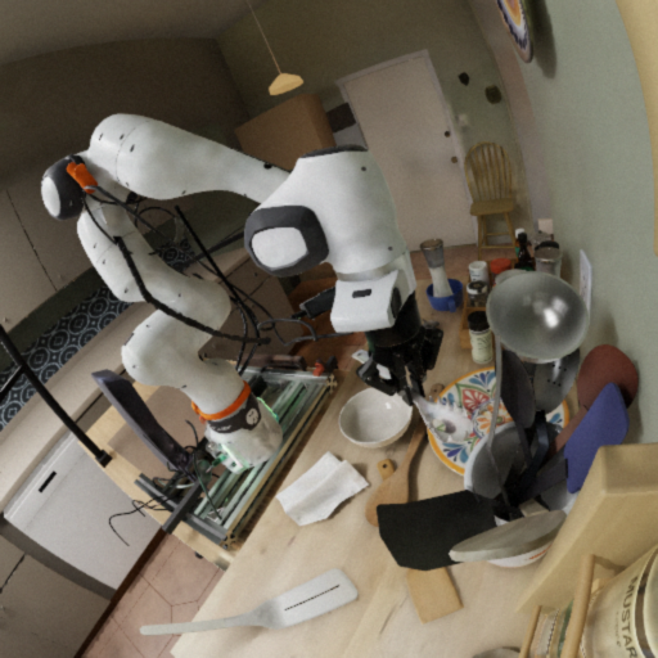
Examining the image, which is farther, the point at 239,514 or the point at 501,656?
the point at 239,514

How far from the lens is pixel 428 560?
0.207 metres

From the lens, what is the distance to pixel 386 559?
0.405 meters

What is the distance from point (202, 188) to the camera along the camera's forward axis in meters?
0.423

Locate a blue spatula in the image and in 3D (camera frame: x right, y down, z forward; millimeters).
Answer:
[602, 422], at (251, 86, 222)

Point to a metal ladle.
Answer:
[555,323]

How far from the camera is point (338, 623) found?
1.102 ft

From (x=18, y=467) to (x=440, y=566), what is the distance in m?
1.803

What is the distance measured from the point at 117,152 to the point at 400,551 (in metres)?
0.546

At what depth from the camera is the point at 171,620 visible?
1066mm

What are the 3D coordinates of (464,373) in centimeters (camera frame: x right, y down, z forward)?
(29.2, 9.5, 66.7)

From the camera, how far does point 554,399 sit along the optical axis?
299 mm

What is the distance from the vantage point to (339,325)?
32.8cm

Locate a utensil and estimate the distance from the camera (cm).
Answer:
(458, 429), 39.2 cm

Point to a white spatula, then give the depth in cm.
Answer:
(273, 614), 36.3 cm

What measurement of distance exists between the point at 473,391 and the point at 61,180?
0.812 meters

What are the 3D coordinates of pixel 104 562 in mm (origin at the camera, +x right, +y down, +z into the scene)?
(-1187, 1235, 1150)

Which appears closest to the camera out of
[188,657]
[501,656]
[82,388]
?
[501,656]

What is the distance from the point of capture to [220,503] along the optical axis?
62.7 centimetres

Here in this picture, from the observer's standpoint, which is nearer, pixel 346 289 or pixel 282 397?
pixel 346 289

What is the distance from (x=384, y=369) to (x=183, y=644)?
24.05 inches
